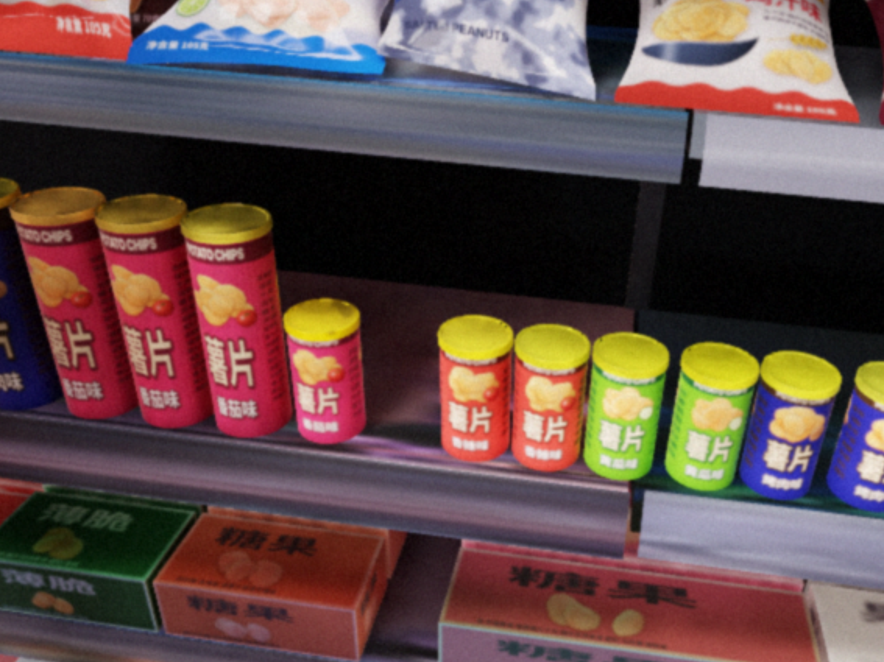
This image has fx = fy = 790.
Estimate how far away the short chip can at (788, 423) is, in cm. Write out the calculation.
Real size: about 13.3 cm
Endpoints: (770, 498), (806, 353)
Size in the image = sqrt((806 - 770)^2 + (498 - 353)^2) = 149 px
Depth = focal length * real size / size in the image = 790 * 13.3 / 149 = 70.5 cm
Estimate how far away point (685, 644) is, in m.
0.816
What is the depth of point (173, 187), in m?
1.024
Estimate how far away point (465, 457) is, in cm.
73.4
